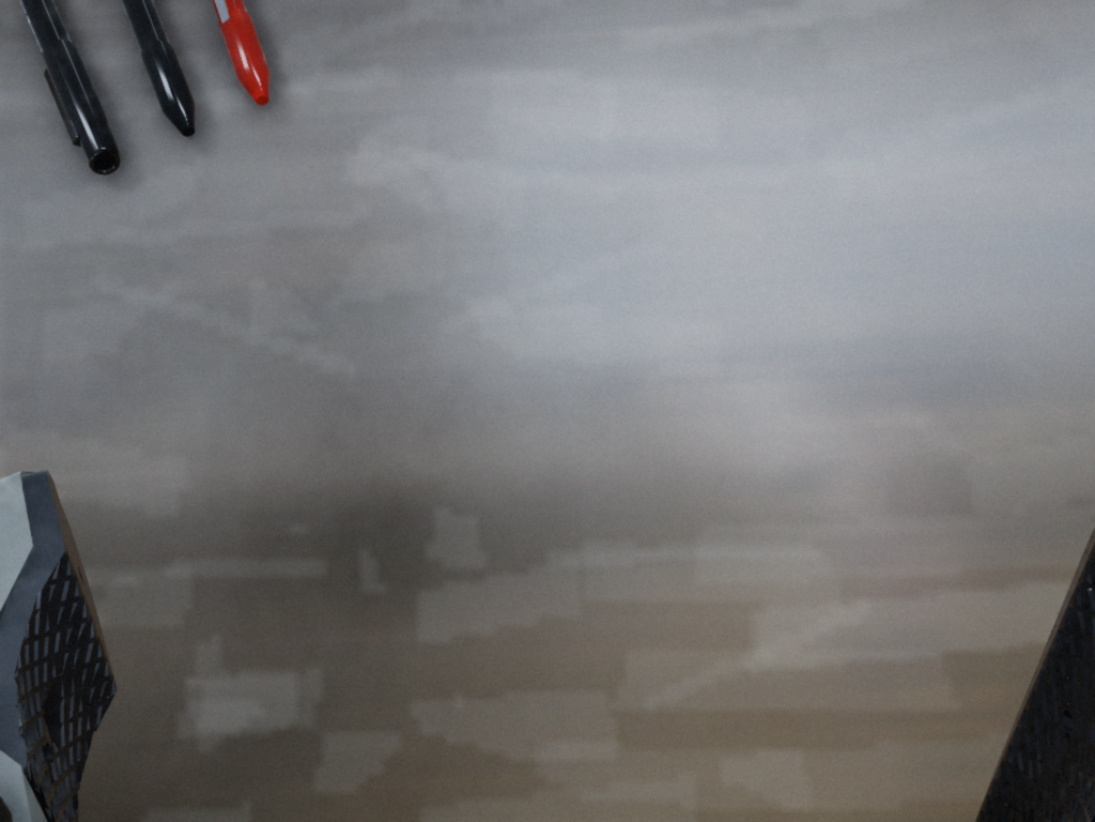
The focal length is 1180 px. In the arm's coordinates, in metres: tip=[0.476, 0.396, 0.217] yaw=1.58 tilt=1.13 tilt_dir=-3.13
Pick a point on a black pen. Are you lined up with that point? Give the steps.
Black pen: pixel (173, 77)
Spot straight below the gripper: (579, 722)
Gap right in the image ≈ -0.129 m
Gap up in the image ≈ 0.185 m
Image right, in the arm's axes = (cos(yaw), sin(yaw)) = (cos(1.58), sin(1.58)) = (-0.009, 1.000)
Image up, in the arm's axes = (-sin(yaw), cos(yaw)) = (-1.000, -0.009)
Move = gap right * image right + gap up * image up = -0.129 * (-0.009, 1.000) + 0.185 * (-1.000, -0.009) = (-0.184, -0.131) m
Target = tip + move = (0.476, 0.396) + (-0.184, -0.131) = (0.292, 0.265) m
Distance to move = sqrt((-0.184)^2 + (-0.131)^2) = 0.226 m
Lined up (within 0.02 m)? 0.226 >= 0.02, so no
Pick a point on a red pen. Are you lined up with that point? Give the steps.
Red pen: pixel (246, 37)
Spot straight below the gripper: (579, 722)
Gap right in the image ≈ -0.109 m
Gap up in the image ≈ 0.200 m
Image right, in the arm's axes = (cos(yaw), sin(yaw)) = (cos(1.58), sin(1.58)) = (-0.009, 1.000)
Image up, in the arm's axes = (-sin(yaw), cos(yaw)) = (-1.000, -0.009)
Move = gap right * image right + gap up * image up = -0.109 * (-0.009, 1.000) + 0.200 * (-1.000, -0.009) = (-0.199, -0.111) m
Target = tip + move = (0.476, 0.396) + (-0.199, -0.111) = (0.277, 0.285) m
Distance to move = sqrt((-0.199)^2 + (-0.111)^2) = 0.228 m
Lined up (within 0.02 m)? 0.228 >= 0.02, so no
